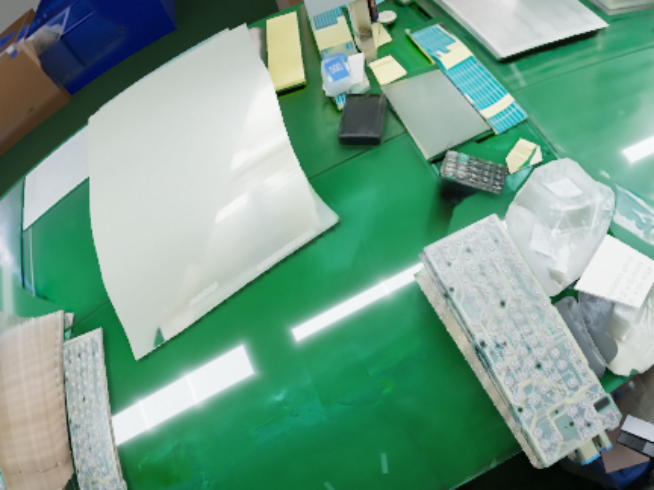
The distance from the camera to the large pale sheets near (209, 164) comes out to 79 centimeters.
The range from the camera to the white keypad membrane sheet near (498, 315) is 53 centimeters.
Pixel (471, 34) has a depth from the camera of 88 centimeters.
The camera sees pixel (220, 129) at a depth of 82 centimeters.
